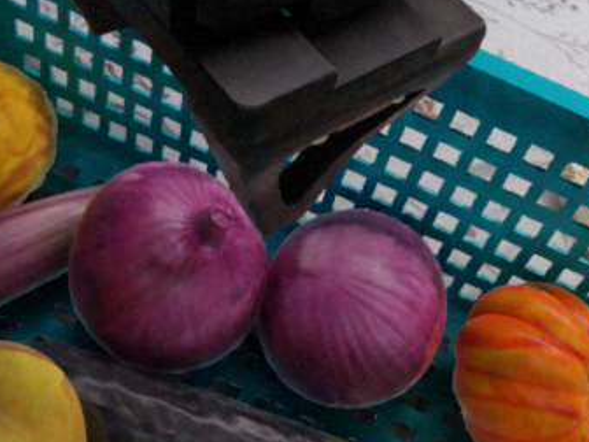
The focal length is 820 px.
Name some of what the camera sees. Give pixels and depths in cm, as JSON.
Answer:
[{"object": "orange red tomato", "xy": [526, 402], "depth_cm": 26.0}, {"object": "round purple onion", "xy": [179, 304], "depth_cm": 26.2}, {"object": "yellow mango", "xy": [0, 411], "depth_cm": 20.5}]

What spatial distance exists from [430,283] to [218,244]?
74 millimetres

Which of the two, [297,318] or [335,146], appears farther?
[297,318]

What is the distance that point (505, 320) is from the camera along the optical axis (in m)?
0.269

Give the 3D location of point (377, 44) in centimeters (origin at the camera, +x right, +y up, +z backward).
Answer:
(1.6, 3.3, -15.3)

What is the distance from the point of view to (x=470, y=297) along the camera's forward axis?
0.341 metres

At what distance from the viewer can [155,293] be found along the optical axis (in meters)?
0.260

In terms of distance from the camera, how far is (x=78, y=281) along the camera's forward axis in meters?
0.268

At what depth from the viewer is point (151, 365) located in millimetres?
272

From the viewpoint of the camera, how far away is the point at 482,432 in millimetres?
280

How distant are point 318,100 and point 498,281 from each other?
19.1 cm

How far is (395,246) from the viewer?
0.923 feet

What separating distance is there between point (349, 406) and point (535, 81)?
0.124 meters

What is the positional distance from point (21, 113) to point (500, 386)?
0.188m

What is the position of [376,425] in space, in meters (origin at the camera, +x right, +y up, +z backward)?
(0.031, -0.076, -0.304)

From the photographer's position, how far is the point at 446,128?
0.276m
